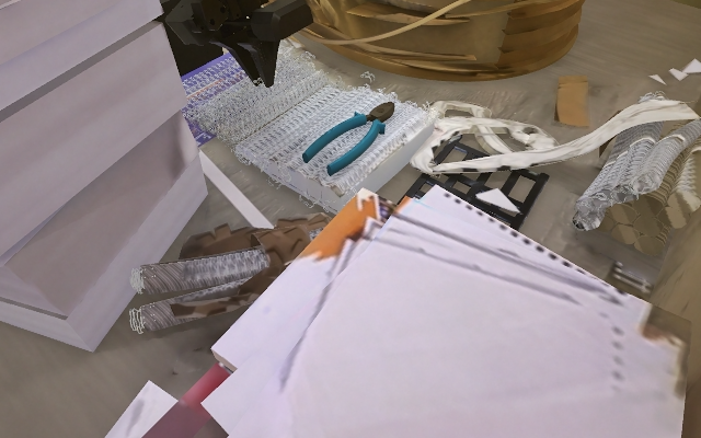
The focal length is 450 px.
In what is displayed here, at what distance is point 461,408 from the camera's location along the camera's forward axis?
0.21 metres

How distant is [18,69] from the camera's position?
10.26 inches

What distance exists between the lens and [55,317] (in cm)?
33.7

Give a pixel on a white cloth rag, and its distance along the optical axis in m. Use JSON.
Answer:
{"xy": [542, 150], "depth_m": 0.551}

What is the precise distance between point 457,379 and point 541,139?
43.8 centimetres

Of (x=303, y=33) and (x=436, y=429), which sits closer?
(x=436, y=429)

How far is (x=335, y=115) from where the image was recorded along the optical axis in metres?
0.56

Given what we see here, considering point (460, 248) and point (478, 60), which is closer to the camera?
point (460, 248)

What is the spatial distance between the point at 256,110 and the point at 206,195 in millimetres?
143

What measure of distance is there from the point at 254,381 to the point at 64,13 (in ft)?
0.81

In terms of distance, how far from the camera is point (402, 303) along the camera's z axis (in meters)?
0.25

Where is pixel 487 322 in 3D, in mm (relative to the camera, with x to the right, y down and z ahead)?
(75, 56, 243)

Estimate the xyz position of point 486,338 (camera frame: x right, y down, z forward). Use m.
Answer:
(0.072, 0.063, 0.237)

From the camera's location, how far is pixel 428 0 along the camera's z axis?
63.9 centimetres

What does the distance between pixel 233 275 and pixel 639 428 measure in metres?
0.32

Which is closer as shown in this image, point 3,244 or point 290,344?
point 290,344

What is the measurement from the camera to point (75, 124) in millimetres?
303

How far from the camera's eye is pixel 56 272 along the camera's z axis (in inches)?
12.64
